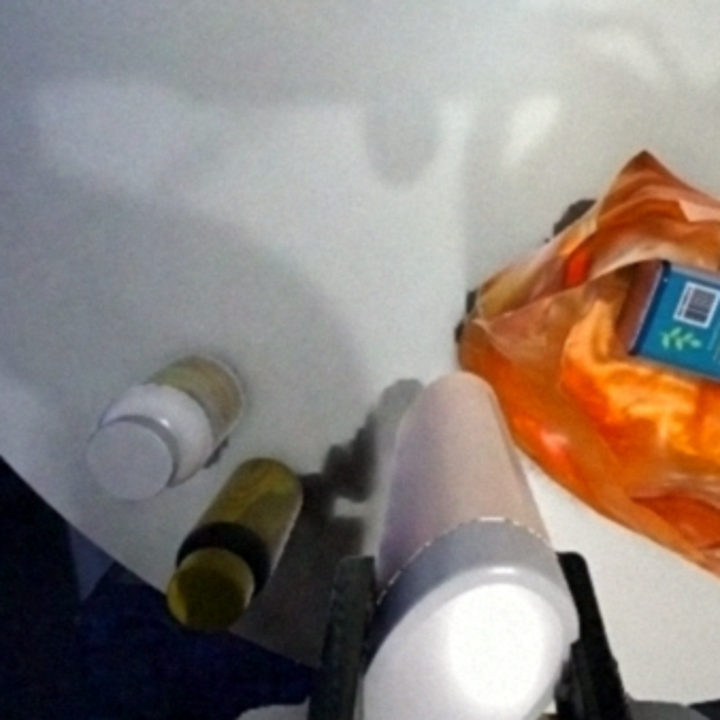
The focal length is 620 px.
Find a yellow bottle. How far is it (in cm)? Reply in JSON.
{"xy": [254, 527], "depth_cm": 32.9}
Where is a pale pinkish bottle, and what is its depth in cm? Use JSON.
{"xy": [442, 450], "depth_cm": 14.4}
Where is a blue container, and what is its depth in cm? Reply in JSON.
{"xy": [661, 322], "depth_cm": 33.1}
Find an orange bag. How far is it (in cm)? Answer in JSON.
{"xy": [678, 452], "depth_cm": 39.5}
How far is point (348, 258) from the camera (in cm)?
36.5
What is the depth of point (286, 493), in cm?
37.7
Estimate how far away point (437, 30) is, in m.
0.33
